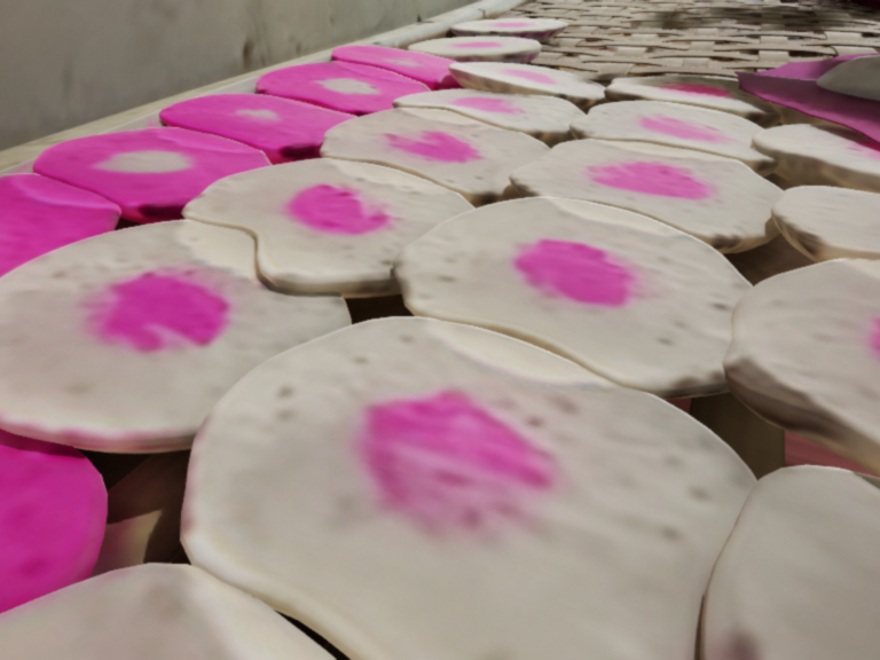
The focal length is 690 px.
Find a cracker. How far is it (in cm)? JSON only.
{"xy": [547, 276], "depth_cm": 15.2}
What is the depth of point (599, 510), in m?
0.094
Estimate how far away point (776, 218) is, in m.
0.175
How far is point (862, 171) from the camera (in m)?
0.202
